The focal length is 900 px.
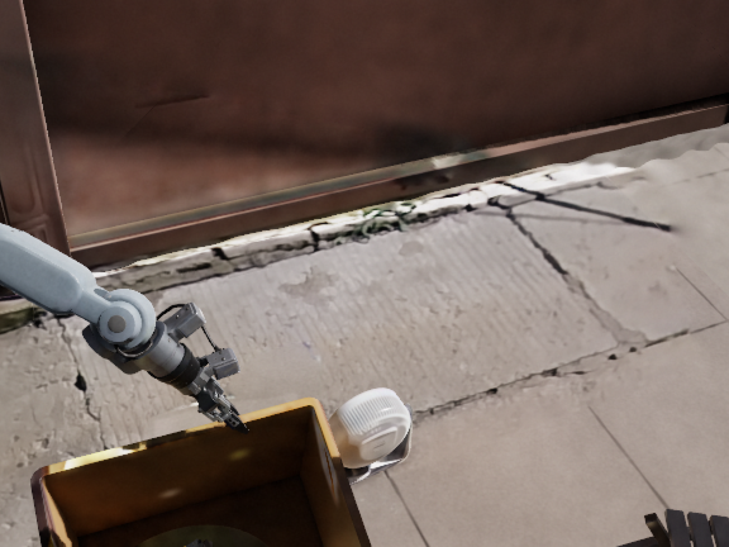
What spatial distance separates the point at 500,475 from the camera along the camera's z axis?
1.871 m

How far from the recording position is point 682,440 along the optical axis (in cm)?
198.4

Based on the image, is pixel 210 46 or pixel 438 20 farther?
pixel 438 20

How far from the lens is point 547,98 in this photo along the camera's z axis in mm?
2577

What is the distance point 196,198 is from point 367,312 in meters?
0.516

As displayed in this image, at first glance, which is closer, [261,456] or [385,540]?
[261,456]

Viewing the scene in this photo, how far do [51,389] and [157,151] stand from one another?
59.7 centimetres

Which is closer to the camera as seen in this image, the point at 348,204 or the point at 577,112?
the point at 348,204

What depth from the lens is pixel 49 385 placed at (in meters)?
1.969

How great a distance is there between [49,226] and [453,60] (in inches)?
42.93

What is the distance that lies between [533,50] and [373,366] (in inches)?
39.41

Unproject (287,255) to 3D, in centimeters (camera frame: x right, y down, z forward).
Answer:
(-19.8, -4.7, 232.0)

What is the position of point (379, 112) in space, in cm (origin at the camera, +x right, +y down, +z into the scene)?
(3.8, -41.9, 233.9)

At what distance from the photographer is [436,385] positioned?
203.1 centimetres

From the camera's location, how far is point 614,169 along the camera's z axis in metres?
2.709

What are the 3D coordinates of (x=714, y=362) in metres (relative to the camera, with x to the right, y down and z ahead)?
(0.834, 0.213, 2.162)

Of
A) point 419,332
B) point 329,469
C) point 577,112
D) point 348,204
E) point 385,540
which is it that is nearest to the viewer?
point 329,469

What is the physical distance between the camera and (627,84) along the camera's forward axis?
2688mm

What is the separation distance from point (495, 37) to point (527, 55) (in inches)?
5.23

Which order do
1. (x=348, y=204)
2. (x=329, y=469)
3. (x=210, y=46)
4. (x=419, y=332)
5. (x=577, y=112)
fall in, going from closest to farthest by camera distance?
(x=329, y=469), (x=210, y=46), (x=419, y=332), (x=348, y=204), (x=577, y=112)

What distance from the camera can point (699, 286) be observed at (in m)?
2.355

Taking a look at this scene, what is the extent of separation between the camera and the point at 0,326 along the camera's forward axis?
6.788 ft

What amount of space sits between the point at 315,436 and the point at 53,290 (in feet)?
1.696
